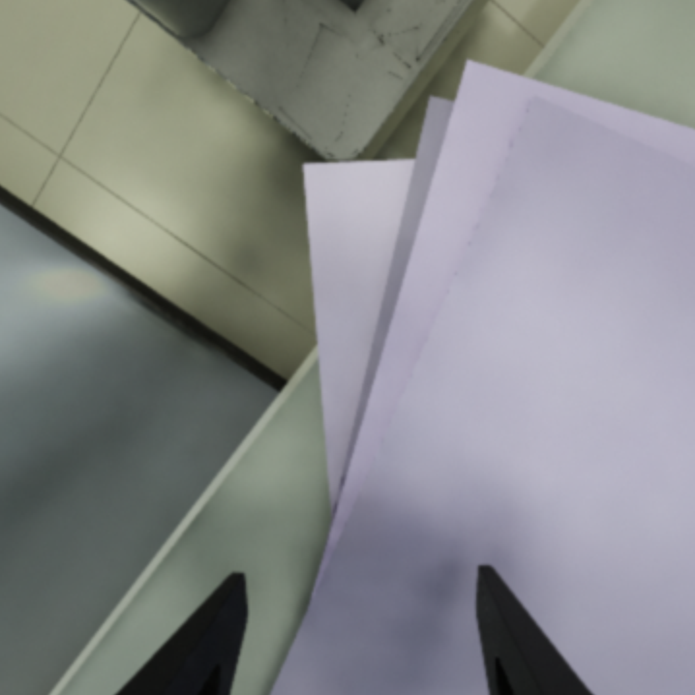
Q1. Depth reading at the spot at (335,376)? Reply in plain English.
A1. The distance between the lens and the spot at (335,376) is 97mm.

Q2. Estimate the camera's range to the spot at (372,452). Reply in plain English.
A2. The range from the camera to the spot at (372,452) is 101mm.

Q3. How much distance lies between the spot at (111,674) and the spot at (372,452), point to point? Reply in plain English.
A3. Straight-line distance, the spot at (111,674) to the spot at (372,452): 118mm.

Q4. Verify: the spot at (490,632) has smaller depth from the camera than the spot at (339,541).
A4. Yes

